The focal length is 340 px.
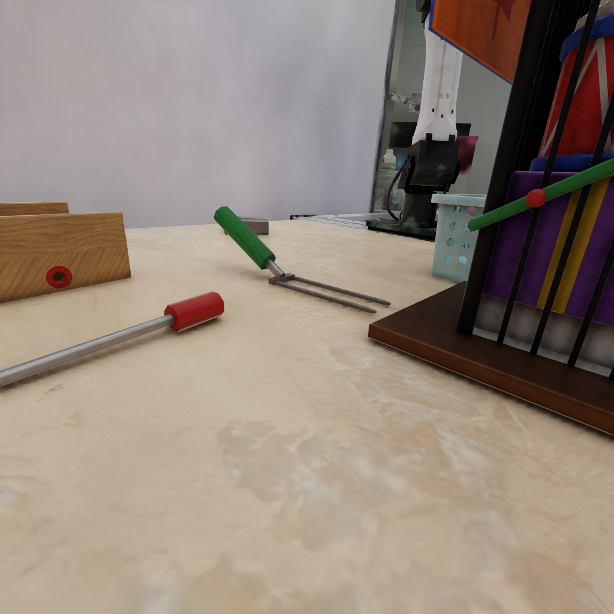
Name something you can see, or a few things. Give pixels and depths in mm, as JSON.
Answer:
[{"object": "rod", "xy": [183, 316], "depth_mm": 197}, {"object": "black barred tower", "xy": [579, 364], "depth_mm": 169}, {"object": "narrow fork", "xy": [223, 215], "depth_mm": 329}, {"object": "light brown wooden block", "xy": [54, 245], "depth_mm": 247}]

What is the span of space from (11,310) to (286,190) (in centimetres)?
65.1

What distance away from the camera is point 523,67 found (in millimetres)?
151

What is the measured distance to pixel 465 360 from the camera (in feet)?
0.552

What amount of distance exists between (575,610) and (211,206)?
69.9 cm

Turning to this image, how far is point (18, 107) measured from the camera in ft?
1.460

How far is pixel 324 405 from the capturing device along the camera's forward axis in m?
0.146

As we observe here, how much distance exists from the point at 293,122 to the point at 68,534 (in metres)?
0.811

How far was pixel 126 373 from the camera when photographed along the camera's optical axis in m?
0.160

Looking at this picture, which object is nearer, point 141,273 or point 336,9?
point 141,273

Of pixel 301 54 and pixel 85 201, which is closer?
pixel 85 201

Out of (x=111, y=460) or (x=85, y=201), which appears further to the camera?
(x=85, y=201)

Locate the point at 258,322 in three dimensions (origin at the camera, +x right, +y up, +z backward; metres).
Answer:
(-0.032, -0.010, -0.224)

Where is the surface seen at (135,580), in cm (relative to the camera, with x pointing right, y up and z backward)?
(-4.0, -6.4, -8.0)

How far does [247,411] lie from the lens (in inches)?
5.47

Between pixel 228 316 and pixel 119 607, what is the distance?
167 mm

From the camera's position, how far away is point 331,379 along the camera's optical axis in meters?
0.164

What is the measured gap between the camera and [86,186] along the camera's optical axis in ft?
1.709
